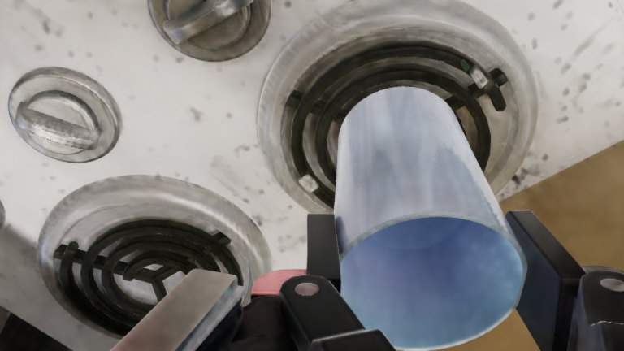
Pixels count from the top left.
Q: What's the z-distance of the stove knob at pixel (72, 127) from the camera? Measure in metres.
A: 0.30 m.
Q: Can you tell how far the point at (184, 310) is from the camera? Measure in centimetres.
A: It's about 11 cm away.
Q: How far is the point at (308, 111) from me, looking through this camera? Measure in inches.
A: 11 in from the camera.
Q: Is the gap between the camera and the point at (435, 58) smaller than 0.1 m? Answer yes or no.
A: no
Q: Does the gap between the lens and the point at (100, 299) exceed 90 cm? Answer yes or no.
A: no
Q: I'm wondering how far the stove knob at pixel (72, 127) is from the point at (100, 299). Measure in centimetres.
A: I'd say 12 cm.
